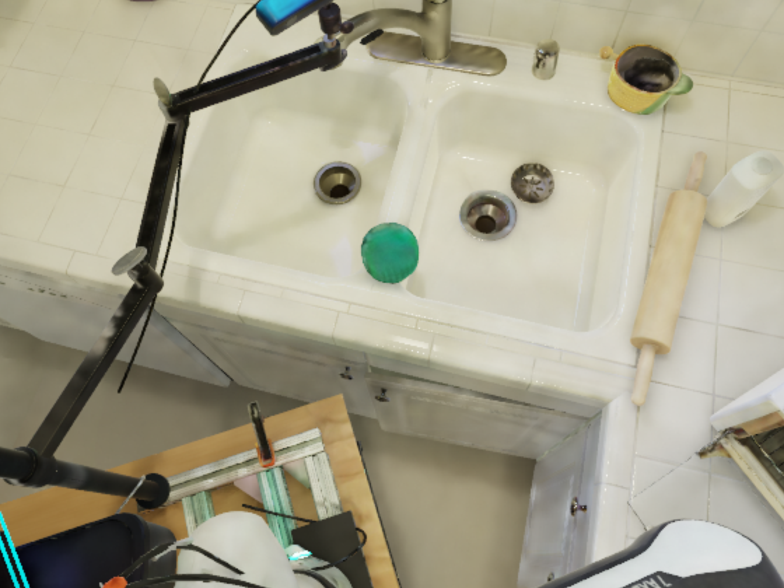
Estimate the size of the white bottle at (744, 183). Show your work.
True span ≈ 14.5 cm
Edges: (707, 221), (774, 154)
Apparent span = √((774 − 707)² + (221 − 154)²) = 95 px
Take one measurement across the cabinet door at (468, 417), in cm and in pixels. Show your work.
True span ≈ 40.8 cm
Edges: (371, 400), (566, 436)
Apparent span = √((566 − 371)² + (436 − 400)²) = 198 px
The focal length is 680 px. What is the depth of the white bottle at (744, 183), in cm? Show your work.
Distance from the camera = focal length × true span / apparent span = 680 × 14.5 / 95 = 103.8 cm
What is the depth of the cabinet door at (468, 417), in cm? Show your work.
Distance from the camera = focal length × true span / apparent span = 680 × 40.8 / 198 = 140.1 cm
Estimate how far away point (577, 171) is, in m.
1.367
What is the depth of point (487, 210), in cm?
140.5
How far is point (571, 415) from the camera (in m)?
1.212
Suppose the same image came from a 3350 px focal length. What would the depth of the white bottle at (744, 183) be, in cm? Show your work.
Distance from the camera = focal length × true span / apparent span = 3350 × 14.5 / 95 = 511.3 cm
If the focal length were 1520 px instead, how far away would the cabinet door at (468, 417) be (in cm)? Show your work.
Distance from the camera = focal length × true span / apparent span = 1520 × 40.8 / 198 = 313.2 cm
